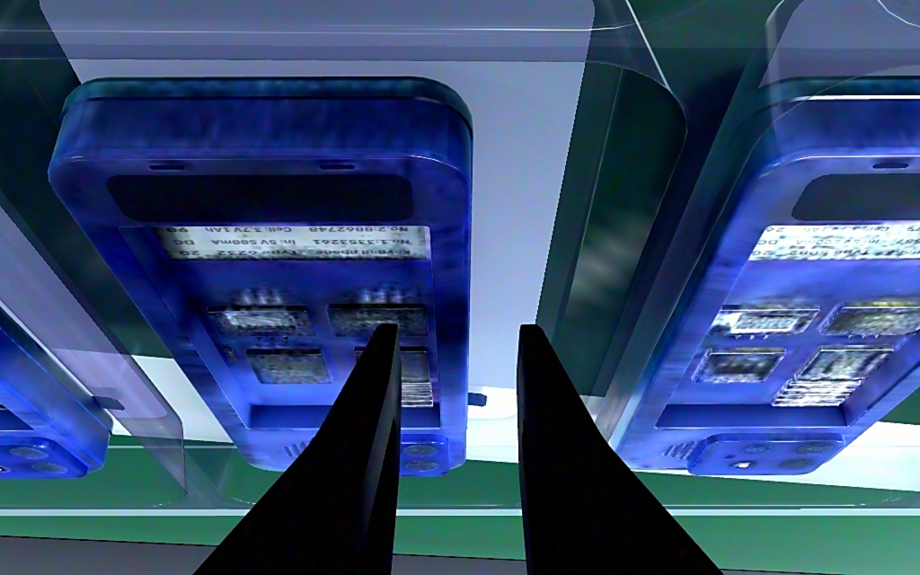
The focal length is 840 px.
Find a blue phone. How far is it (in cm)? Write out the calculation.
Location: (306, 238)
Opposite edges: (115, 276), (470, 276)
Size in pixels = 470 - 115 = 355 px
Physical size ≈ 5.4 cm
Distance = focal length × physical size / size in pixels = 840 × 5.4 / 355 = 12.8 cm
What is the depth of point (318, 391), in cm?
18.2
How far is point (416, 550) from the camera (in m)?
0.366
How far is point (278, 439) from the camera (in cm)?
19.2
